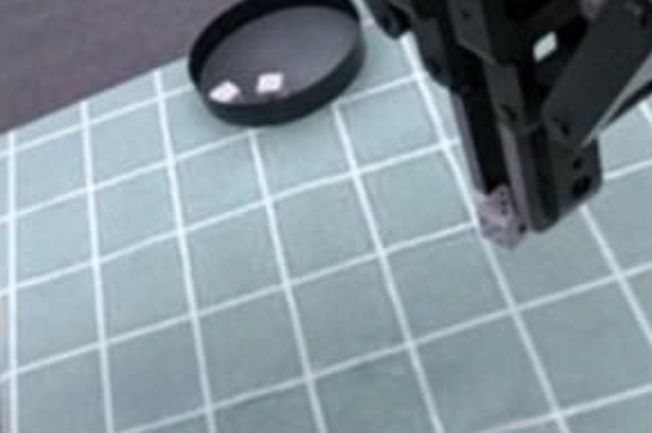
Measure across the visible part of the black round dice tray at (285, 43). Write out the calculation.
Real size ~ 8.4 cm
Edge pixels: (191, 85), (363, 28)
Size in pixels = sqrt((363 - 191)**2 + (85 - 28)**2) = 181 px
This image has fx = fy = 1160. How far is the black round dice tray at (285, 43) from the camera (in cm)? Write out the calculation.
Distance = focal length * real size / size in pixels = 1160 * 8.4 / 181 = 53.8 cm
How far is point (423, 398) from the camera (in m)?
0.405
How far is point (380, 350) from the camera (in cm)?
42.3
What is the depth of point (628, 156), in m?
0.445
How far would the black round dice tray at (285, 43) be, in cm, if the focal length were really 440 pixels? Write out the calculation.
Distance = focal length * real size / size in pixels = 440 * 8.4 / 181 = 20.4 cm
